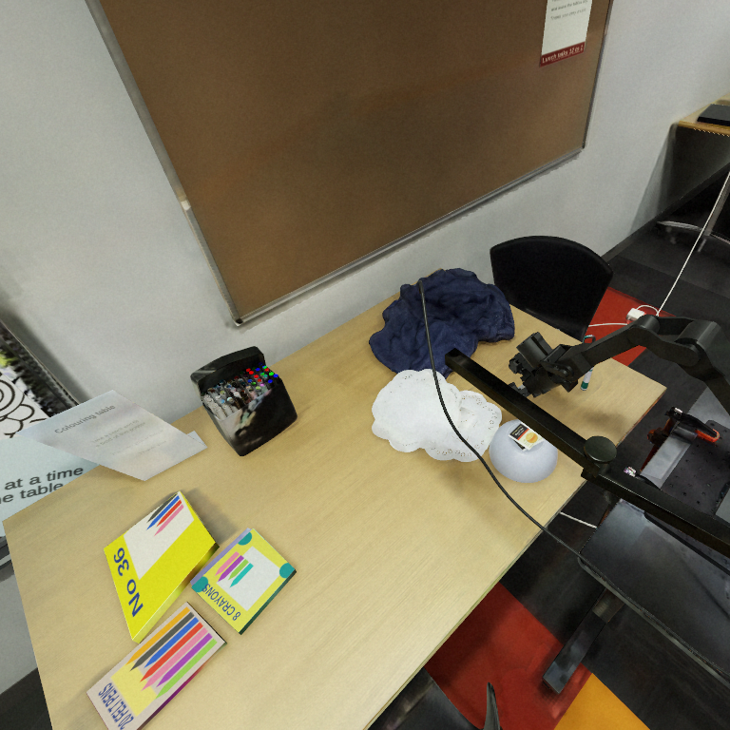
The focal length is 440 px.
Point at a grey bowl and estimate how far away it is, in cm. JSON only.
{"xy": [514, 458], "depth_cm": 104.4}
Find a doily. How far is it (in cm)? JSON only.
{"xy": [424, 406], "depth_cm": 124.1}
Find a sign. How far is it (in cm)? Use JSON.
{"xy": [144, 454], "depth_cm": 108.9}
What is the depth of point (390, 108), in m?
1.260
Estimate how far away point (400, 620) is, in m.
0.867
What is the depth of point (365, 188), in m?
1.338
